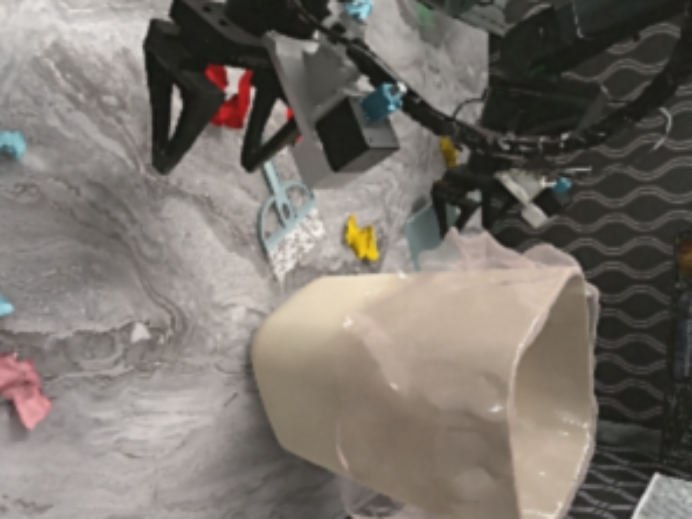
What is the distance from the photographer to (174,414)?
469 mm

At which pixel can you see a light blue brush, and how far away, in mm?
(277, 244), 586 mm

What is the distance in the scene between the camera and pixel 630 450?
108.2cm

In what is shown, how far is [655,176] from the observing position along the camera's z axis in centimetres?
104.9

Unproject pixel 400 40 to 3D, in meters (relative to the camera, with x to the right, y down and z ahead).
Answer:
(0.051, -0.302, 0.829)

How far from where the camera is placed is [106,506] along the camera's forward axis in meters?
0.402

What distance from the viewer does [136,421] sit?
1.413 feet

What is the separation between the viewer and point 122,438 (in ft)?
1.370

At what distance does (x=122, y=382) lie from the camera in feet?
1.373

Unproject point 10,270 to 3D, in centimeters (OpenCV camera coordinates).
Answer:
(-25.0, 0.7, 33.5)

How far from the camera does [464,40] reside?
3.311 ft
